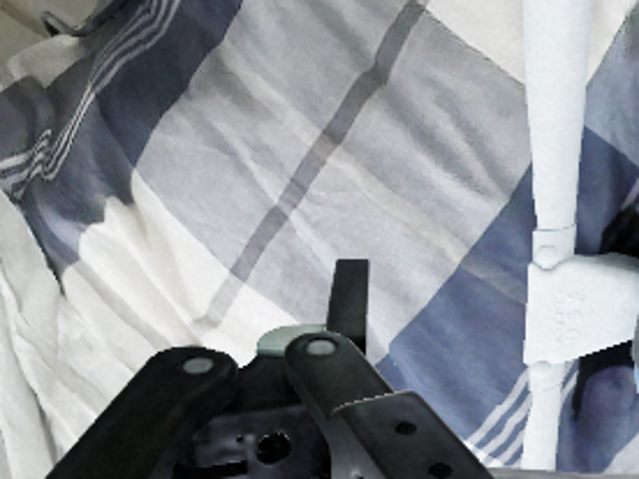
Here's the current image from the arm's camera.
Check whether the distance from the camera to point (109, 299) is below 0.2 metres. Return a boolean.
false
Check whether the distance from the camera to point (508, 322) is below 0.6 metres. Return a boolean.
true
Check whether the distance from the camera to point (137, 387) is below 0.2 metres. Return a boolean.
true
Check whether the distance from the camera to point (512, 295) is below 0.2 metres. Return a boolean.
false
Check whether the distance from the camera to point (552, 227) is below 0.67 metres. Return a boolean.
true
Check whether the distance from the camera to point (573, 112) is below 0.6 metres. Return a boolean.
true
